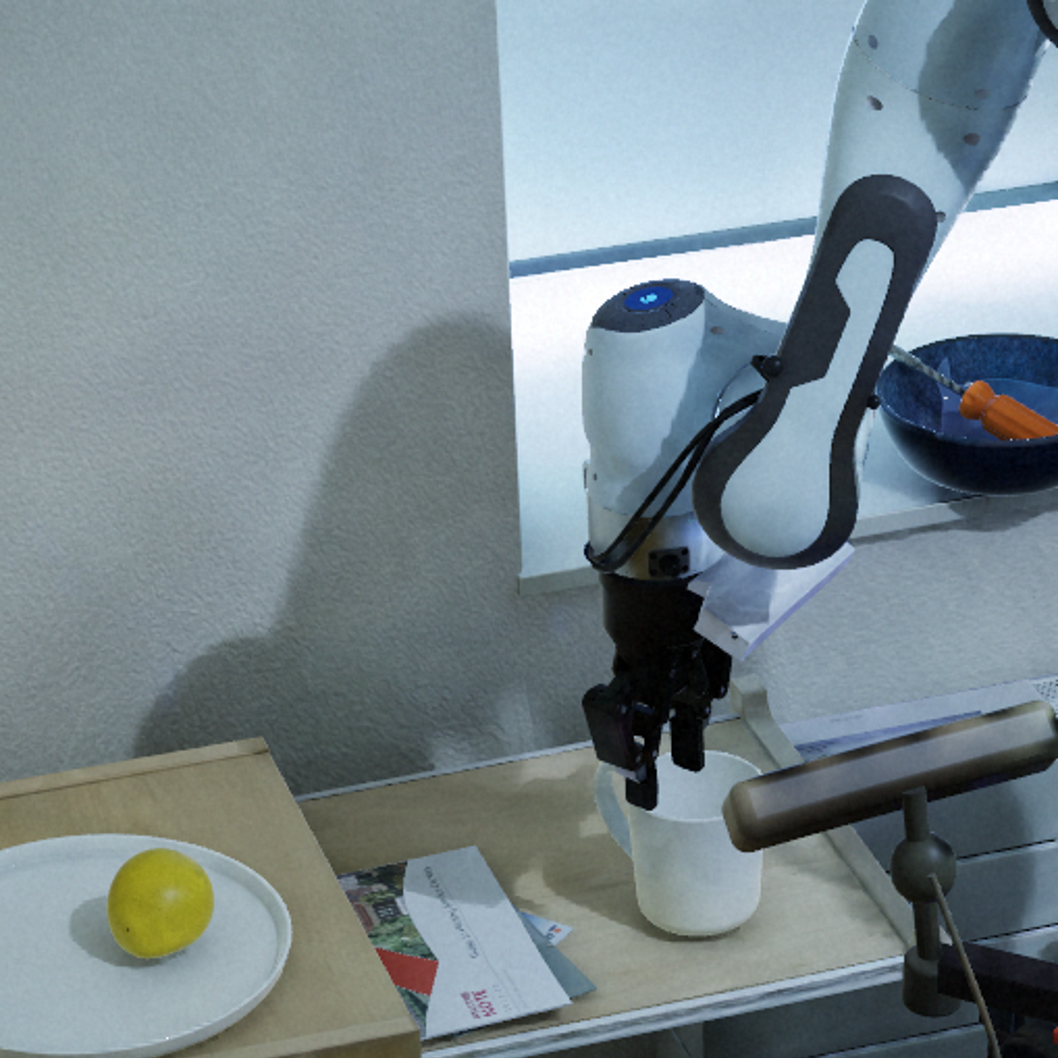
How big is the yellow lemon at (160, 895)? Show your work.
Actual span ≈ 7.1 cm
Edges: (160, 848), (160, 955)
Span in pixels = 955 - 848 = 107 px
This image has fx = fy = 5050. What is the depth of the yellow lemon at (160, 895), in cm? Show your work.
Distance = focal length × actual span / span in pixels = 5050 × 7.1 / 107 = 335.1 cm
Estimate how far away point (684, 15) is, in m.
3.891
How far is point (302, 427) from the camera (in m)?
3.523
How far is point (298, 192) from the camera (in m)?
3.441
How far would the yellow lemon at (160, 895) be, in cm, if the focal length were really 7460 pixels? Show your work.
Distance = focal length × actual span / span in pixels = 7460 × 7.1 / 107 = 495.0 cm
